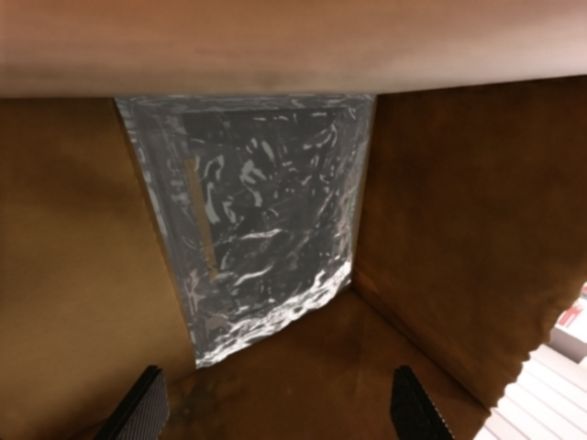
1. The plastic package @ (x=228, y=164) is how far from the surface at (x=382, y=49) (cm)? Round it. Spell it out.
Eleven centimetres.
2. Report the depth value at the plastic package @ (x=228, y=164). [cm] Round it. Spell it out.
Thirteen centimetres.
3. depth of the surface at (x=158, y=332)
[cm] Round it. Spell it out.
Seventeen centimetres.
4. At what distance from the camera does the surface at (x=65, y=378) appear (cm)? Round it. Spell it out.
Fifteen centimetres.
5. Range to the surface at (x=548, y=94) (cm)? Round it. Spell it out.
Twelve centimetres.
6. Which one's nearer, the surface at (x=402, y=333) or the surface at (x=44, y=340)?
The surface at (x=44, y=340).
